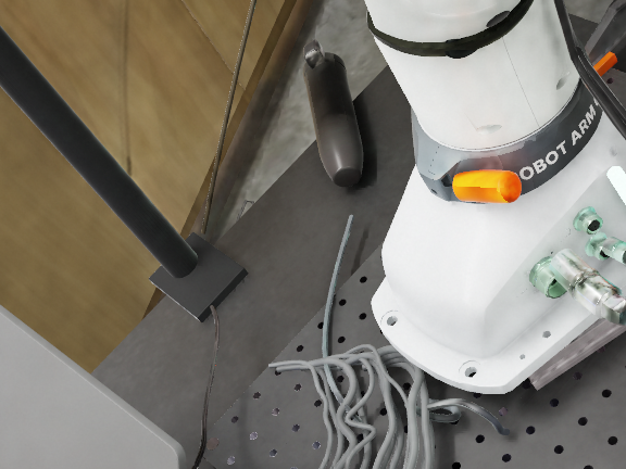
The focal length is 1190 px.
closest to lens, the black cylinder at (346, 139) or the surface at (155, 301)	The black cylinder at (346, 139)
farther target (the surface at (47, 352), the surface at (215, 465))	The surface at (215, 465)
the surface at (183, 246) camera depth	1048 millimetres
